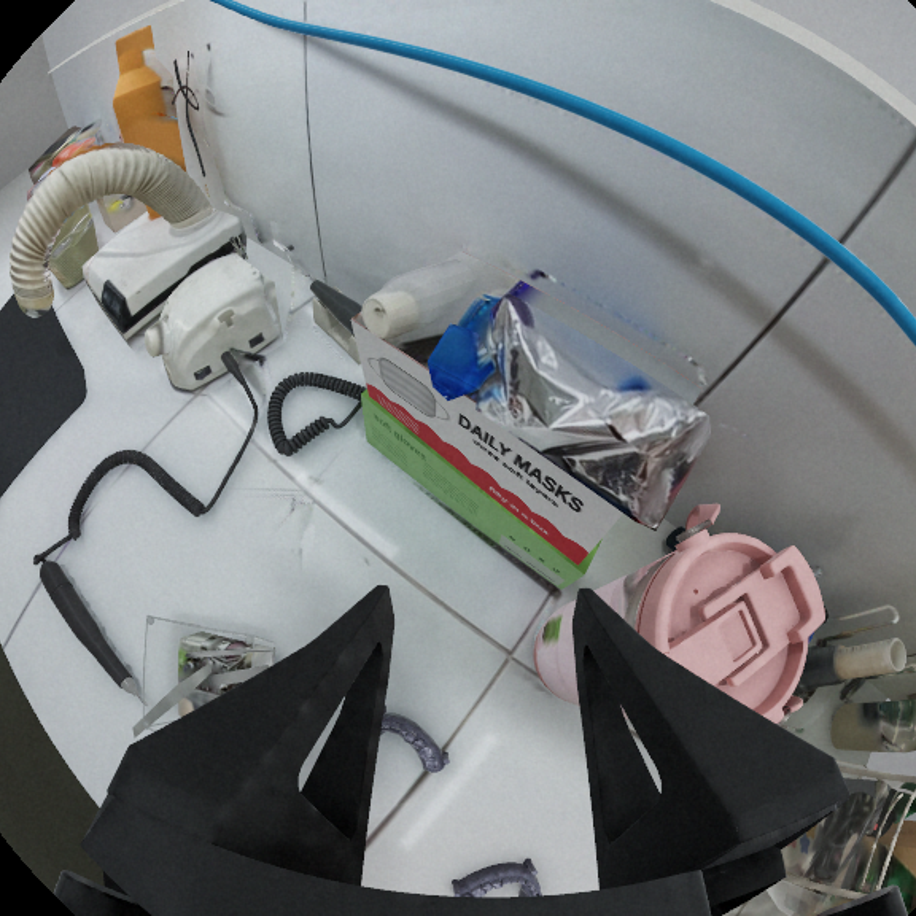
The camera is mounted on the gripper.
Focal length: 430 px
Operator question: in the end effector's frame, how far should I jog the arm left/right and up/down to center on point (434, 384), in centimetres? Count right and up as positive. -2.7, 2.0
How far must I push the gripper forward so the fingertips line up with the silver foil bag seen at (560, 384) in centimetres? 11.1
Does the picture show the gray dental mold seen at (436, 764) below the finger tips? Yes
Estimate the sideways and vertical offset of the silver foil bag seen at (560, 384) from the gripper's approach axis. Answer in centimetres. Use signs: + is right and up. 3.4, 2.7
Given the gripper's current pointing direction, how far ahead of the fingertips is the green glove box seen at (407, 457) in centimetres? 23.8
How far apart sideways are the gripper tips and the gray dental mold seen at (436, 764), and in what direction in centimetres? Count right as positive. -3.9
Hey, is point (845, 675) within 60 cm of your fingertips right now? Yes
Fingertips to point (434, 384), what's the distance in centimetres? 13.8
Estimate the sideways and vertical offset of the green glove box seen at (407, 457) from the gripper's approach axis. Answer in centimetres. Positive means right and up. -6.8, -7.2
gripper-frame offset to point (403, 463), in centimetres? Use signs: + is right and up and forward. -7.5, -8.5, 25.2
